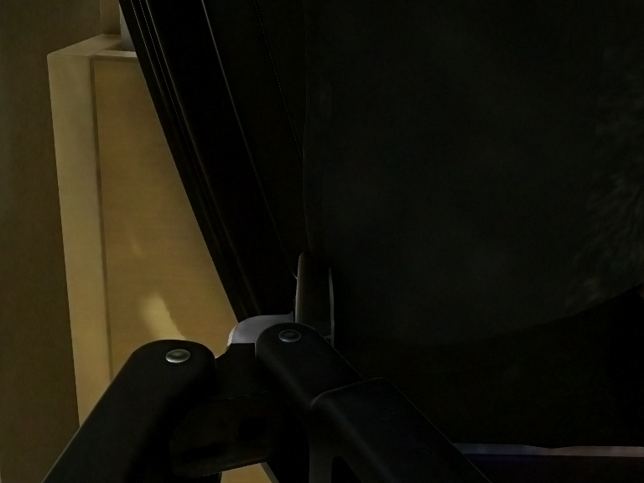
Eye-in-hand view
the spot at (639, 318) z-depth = 14.0 cm
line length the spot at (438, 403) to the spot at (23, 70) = 43.2 cm
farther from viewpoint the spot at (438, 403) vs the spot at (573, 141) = the spot at (438, 403)
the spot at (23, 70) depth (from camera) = 48.4 cm
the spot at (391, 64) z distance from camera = 12.6 cm
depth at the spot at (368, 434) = 8.8 cm
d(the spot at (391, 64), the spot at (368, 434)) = 6.8 cm
